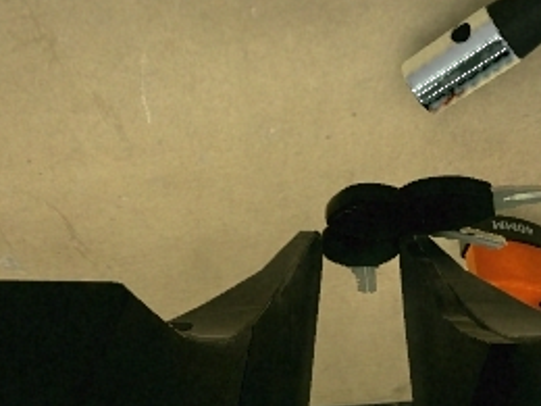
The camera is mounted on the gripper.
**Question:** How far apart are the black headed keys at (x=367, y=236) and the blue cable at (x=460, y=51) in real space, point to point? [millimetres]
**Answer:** Roughly 83 millimetres.

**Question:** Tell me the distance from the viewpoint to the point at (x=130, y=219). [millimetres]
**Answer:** Roughly 296 millimetres.

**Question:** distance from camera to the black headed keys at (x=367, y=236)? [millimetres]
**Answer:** Roughly 136 millimetres.

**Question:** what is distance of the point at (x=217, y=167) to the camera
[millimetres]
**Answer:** Roughly 260 millimetres.

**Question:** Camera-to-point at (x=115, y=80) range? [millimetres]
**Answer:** Roughly 237 millimetres.

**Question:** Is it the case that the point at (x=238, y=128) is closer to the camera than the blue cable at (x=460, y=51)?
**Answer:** No.

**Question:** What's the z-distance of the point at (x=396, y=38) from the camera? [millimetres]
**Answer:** Roughly 194 millimetres.

